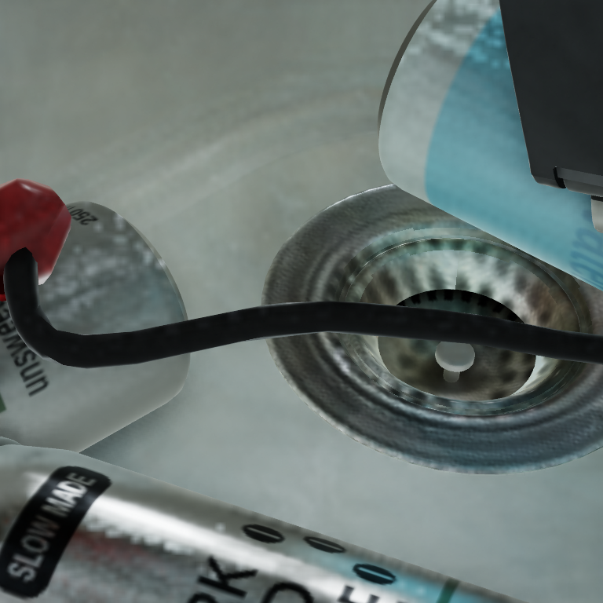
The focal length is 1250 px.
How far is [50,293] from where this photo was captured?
0.283 m

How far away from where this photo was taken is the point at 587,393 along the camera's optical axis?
346mm

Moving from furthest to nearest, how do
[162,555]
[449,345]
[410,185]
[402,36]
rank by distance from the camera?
[402,36] → [449,345] → [410,185] → [162,555]

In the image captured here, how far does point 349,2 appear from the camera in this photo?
39.7cm

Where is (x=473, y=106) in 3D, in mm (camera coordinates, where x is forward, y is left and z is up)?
(287, -39, 45)

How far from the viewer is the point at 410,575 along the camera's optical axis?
23.3 cm

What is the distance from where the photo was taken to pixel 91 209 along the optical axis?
0.303 m

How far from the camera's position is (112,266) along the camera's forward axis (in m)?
0.291

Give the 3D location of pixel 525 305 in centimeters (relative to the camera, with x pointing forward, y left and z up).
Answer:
(38.5, -6.9, -0.1)

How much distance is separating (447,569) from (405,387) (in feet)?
0.203

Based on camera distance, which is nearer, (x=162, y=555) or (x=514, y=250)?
(x=162, y=555)

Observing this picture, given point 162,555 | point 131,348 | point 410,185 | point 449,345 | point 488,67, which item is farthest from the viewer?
point 449,345

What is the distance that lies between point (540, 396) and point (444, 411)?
2.8 cm

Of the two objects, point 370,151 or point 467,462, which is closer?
point 467,462

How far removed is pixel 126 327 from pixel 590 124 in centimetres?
11.9

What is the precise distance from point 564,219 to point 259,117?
14.4 centimetres

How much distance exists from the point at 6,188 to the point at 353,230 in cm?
19.3

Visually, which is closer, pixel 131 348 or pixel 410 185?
pixel 131 348

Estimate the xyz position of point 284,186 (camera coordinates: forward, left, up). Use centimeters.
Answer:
(39.2, 0.5, 3.6)

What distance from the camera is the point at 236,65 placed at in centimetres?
39.1

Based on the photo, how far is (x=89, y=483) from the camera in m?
0.244

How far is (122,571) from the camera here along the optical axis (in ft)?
0.748

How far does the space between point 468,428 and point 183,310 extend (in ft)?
0.284
